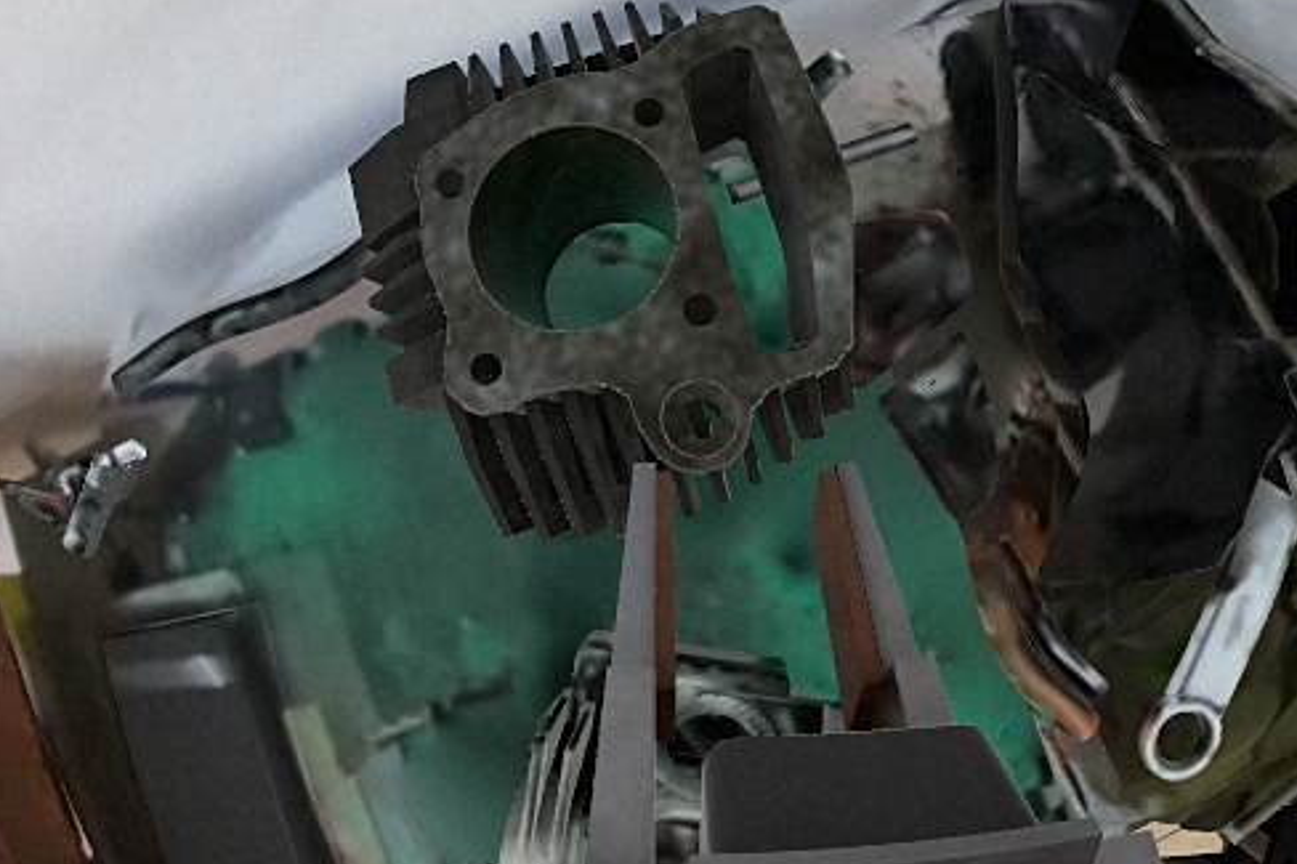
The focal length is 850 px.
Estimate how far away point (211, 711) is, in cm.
28.4
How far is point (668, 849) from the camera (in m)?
0.226
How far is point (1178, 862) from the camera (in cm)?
63.3
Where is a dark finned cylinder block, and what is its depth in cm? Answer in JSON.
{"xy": [463, 179], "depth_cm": 21.5}
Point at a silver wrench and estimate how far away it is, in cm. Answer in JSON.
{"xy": [1237, 607], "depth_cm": 24.6}
